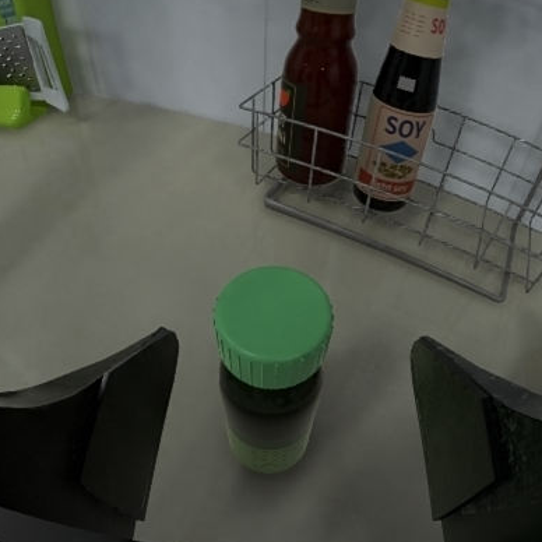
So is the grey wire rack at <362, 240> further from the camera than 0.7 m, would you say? no
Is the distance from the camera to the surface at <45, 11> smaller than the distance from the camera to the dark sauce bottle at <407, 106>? no
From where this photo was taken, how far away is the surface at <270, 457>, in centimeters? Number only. 17.6
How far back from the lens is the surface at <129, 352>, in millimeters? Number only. 115
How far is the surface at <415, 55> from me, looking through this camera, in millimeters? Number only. 219
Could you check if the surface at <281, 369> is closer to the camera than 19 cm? yes
